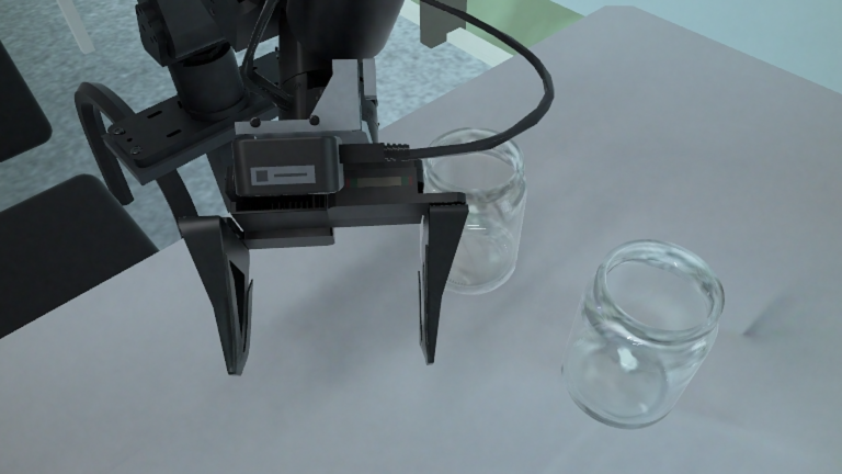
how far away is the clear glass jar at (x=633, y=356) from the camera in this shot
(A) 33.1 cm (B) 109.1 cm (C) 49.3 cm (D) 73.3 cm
A
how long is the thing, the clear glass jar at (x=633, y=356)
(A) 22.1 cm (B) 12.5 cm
B
